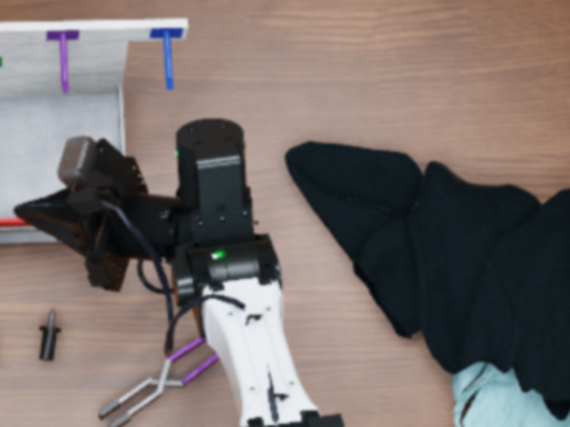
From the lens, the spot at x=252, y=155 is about 2.54 m away.
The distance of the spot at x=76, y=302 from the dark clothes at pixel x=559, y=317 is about 0.45 m.
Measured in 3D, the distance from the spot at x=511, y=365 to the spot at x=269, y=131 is 0.34 m.
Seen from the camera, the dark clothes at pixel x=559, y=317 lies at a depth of 2.43 m.
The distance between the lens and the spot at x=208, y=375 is 2.47 m.
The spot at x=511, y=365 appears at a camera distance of 2.42 m.
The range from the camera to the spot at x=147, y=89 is 2.55 m.
